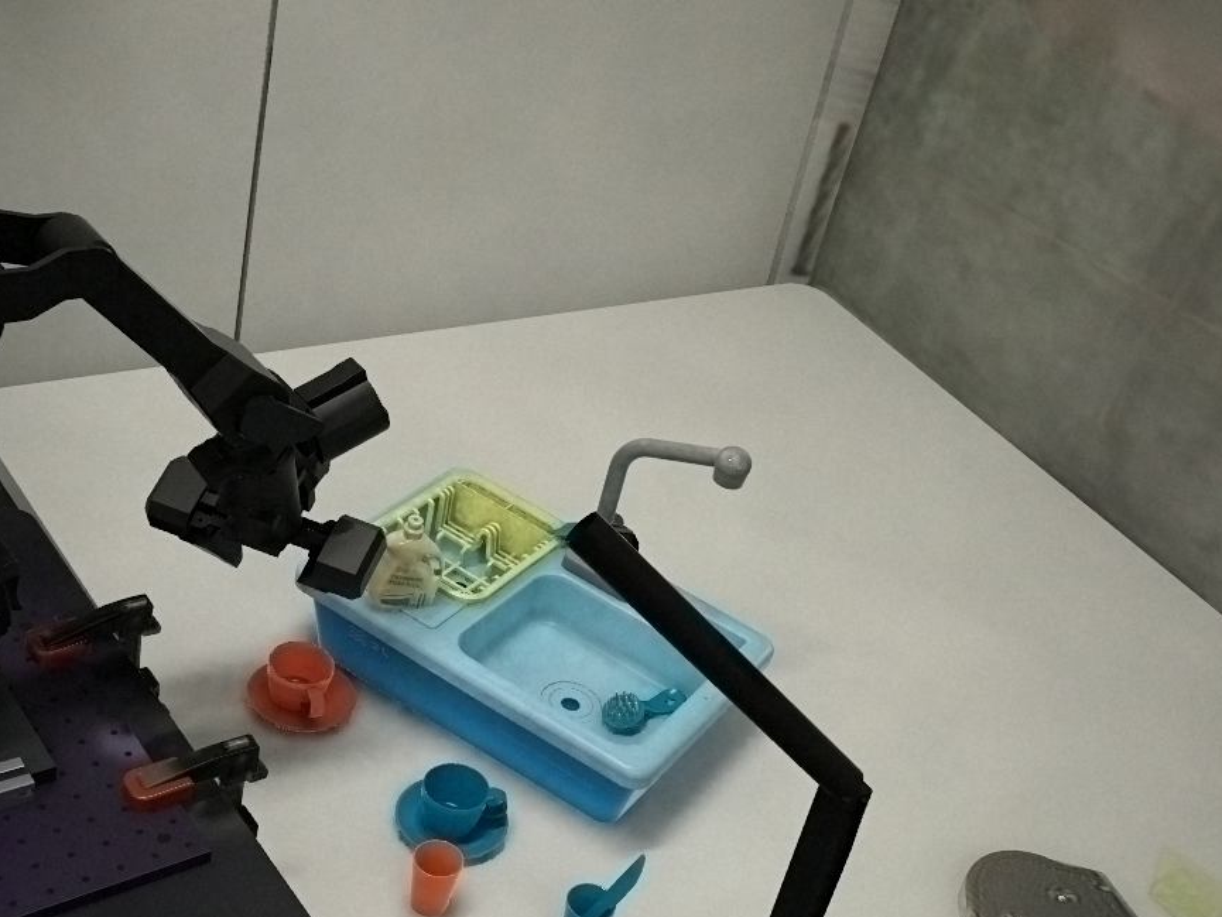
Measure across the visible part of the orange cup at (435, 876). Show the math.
Physical size: about 6.2 cm
Opposite edges: (432, 916), (439, 840)
Size in the image = sqrt((439 - 432)^2 + (916 - 840)^2) = 76 px
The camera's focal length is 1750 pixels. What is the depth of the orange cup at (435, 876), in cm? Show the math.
Distance from the camera = focal length * physical size / size in the image = 1750 * 6.2 / 76 = 142.8 cm
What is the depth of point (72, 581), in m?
1.48
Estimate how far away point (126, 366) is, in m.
1.96
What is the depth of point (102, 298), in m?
1.13
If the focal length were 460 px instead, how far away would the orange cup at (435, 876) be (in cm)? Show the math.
Distance from the camera = focal length * physical size / size in the image = 460 * 6.2 / 76 = 37.5 cm
